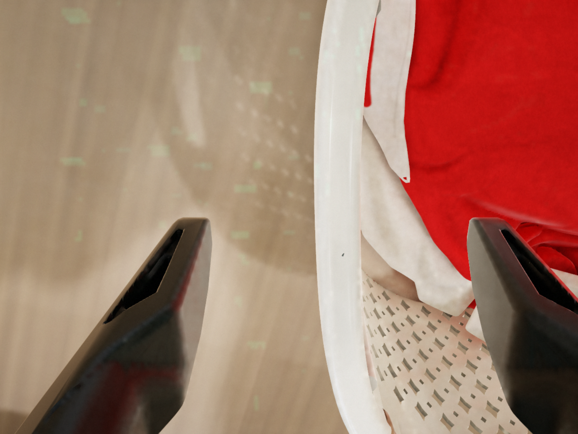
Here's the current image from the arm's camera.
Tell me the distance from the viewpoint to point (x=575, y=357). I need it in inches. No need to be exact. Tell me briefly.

Somewhere near 3 inches.

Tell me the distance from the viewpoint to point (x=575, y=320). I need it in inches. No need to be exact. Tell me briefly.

Somewhere near 3 inches.

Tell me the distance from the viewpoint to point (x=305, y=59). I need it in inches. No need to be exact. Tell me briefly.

Somewhere near 11 inches.

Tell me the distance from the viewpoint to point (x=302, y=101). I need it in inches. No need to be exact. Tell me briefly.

Somewhere near 11 inches.

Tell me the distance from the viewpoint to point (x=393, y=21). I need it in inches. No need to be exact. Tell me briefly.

Somewhere near 8 inches.

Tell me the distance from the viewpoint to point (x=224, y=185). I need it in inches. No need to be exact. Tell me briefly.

Somewhere near 11 inches.

